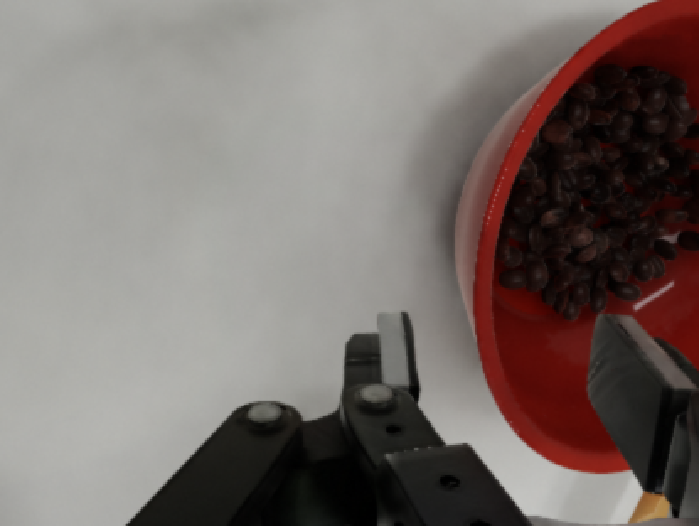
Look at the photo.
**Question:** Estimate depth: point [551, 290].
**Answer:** 286 mm

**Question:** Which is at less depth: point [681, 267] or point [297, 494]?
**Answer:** point [297, 494]

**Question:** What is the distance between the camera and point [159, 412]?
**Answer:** 237 mm

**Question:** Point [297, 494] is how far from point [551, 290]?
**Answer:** 197 mm

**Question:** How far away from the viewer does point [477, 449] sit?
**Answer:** 308 mm

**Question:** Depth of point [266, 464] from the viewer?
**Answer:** 103 mm

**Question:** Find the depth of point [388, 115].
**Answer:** 244 mm

